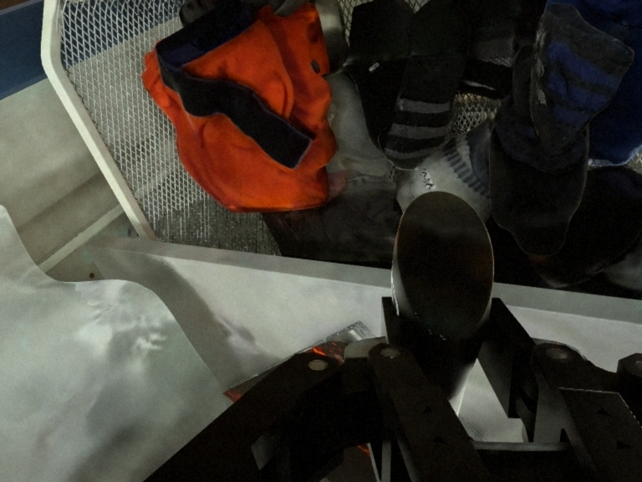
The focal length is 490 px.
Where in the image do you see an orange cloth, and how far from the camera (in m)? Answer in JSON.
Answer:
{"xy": [226, 96], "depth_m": 0.376}

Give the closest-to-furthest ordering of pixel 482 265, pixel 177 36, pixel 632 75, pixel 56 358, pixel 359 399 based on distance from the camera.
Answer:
1. pixel 359 399
2. pixel 482 265
3. pixel 632 75
4. pixel 56 358
5. pixel 177 36

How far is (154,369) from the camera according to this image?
0.337m

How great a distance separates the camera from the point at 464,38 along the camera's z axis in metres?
0.321

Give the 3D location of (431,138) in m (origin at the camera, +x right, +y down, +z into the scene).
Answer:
(0.079, -0.073, 0.351)

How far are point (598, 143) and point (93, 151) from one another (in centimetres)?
37.5

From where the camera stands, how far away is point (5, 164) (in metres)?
0.386

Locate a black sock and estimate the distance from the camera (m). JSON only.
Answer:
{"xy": [379, 69], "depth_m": 0.349}

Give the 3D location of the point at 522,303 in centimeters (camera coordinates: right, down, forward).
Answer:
(10.1, 3.1, 24.7)

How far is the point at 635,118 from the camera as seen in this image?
1.002 ft

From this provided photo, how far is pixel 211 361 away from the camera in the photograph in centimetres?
44.9

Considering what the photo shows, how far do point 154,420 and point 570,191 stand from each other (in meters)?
0.306

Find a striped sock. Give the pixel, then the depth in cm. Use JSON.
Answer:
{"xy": [424, 68], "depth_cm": 33.2}

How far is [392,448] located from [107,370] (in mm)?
272

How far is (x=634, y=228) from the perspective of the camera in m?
0.338

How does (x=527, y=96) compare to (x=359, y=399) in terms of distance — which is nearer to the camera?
(x=359, y=399)

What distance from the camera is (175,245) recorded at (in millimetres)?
383

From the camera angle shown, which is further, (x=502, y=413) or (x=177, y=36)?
(x=177, y=36)

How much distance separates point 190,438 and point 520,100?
1.071 ft

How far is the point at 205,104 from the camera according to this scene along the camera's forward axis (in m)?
0.375
